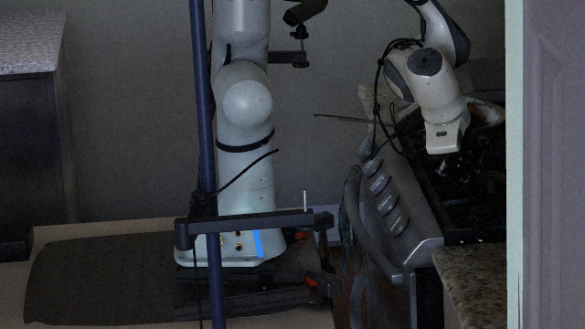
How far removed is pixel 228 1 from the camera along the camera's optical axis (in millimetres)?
3067

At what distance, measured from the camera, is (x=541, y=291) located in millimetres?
2242

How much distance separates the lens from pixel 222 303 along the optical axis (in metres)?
2.961

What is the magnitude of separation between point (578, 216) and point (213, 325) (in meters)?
1.102

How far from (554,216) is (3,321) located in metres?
1.329

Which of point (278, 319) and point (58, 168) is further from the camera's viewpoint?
point (58, 168)

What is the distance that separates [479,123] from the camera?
3.717m

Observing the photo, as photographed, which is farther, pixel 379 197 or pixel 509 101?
pixel 379 197

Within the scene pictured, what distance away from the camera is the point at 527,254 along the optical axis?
2280 millimetres

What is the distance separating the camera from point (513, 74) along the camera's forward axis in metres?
2.275

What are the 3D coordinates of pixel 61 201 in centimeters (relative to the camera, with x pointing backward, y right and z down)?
(-493.2, -69.2, 11.1)

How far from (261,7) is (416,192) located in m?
0.635

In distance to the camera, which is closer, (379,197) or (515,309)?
(515,309)

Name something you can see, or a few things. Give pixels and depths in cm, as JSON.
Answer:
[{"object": "stove knob", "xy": [390, 199], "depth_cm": 348.6}, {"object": "frying pan", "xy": [325, 116], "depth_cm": 366.5}, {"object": "grate", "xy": [437, 182], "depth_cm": 354.9}]

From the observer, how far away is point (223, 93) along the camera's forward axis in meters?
3.066

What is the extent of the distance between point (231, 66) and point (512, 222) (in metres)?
0.925

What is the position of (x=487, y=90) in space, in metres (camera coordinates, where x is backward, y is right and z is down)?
(-4.057, 0.481, -0.182)

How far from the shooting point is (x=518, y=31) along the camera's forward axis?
2217mm
